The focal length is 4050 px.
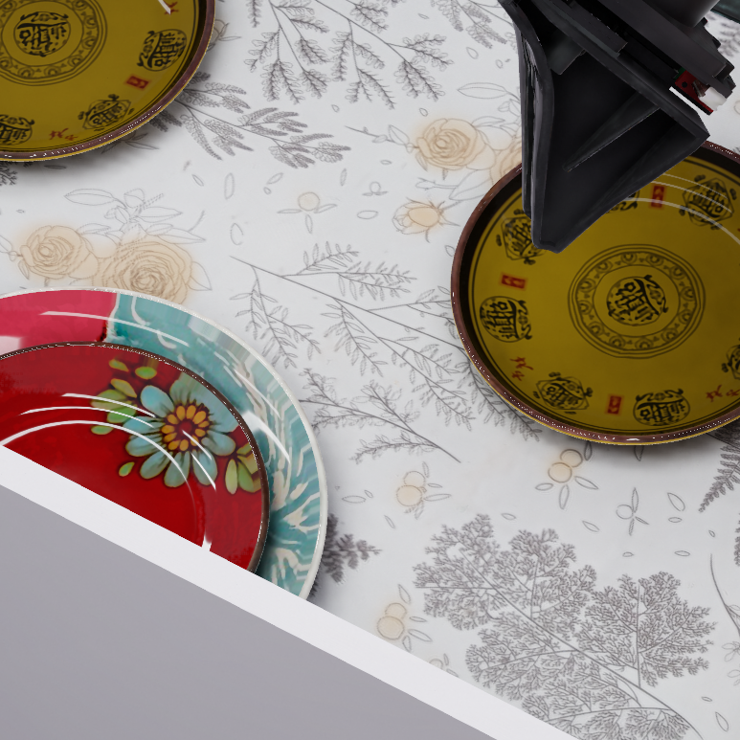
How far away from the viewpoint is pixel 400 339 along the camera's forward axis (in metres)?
1.659

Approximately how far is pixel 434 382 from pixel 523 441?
0.046 meters

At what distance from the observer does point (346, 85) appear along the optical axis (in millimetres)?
1730

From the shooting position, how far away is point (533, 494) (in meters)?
1.616

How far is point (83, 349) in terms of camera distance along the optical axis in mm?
1630

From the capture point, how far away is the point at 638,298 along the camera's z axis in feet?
5.431

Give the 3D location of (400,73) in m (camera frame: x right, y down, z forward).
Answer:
(0.013, -0.127, 1.731)

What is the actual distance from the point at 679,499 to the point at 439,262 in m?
0.150

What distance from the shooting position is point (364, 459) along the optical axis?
1.630 meters

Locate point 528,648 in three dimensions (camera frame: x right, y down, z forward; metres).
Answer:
(0.062, 0.109, 1.580)

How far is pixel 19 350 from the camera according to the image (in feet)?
5.346

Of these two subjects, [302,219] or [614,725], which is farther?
[302,219]

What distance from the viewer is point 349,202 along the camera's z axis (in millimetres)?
1697

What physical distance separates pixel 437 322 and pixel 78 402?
5.99 inches

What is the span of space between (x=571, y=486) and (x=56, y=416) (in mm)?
208

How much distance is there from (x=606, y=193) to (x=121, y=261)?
0.265 m

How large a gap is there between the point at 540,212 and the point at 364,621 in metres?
0.191

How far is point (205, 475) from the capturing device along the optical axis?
1609 millimetres

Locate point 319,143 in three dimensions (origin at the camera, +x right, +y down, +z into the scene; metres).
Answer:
(-0.022, -0.096, 1.714)
